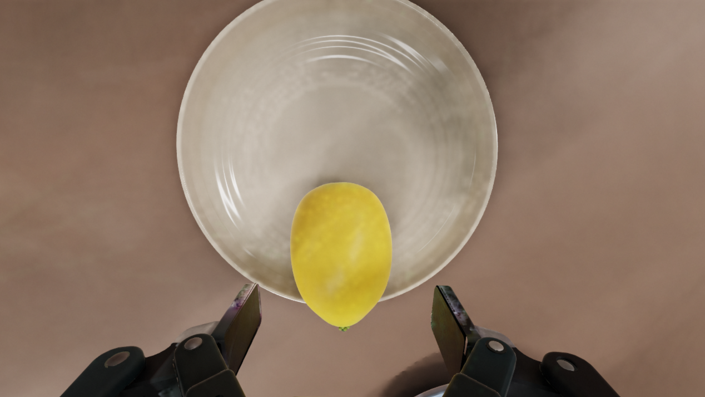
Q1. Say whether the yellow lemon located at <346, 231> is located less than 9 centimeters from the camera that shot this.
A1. nope

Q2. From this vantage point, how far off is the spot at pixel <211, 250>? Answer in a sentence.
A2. The spot at pixel <211, 250> sits 21.9 centimeters from the camera.

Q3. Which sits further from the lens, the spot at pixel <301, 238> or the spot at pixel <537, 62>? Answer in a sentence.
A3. Of the spot at pixel <537, 62> and the spot at pixel <301, 238>, the camera is farther from the spot at pixel <537, 62>.

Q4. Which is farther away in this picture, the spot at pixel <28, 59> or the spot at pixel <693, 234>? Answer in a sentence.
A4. In terms of distance to the camera, between the spot at pixel <28, 59> and the spot at pixel <693, 234> the larger belongs to the spot at pixel <693, 234>.

